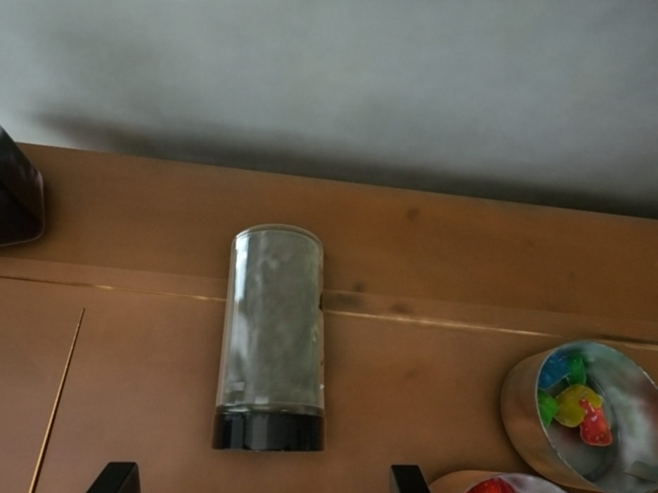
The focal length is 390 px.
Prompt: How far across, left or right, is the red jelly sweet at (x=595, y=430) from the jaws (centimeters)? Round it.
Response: 14cm right

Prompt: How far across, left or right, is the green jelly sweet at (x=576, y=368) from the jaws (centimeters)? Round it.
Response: 14cm right

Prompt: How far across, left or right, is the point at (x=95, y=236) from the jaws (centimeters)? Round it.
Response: 10cm left

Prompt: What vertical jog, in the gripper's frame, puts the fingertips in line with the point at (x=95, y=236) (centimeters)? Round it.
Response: 6cm up

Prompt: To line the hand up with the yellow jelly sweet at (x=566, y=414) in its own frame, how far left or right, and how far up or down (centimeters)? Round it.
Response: 13cm right, 2cm down

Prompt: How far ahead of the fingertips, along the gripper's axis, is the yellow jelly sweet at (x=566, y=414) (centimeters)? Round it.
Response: 7cm

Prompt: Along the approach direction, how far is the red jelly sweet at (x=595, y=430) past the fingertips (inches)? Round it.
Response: 3in

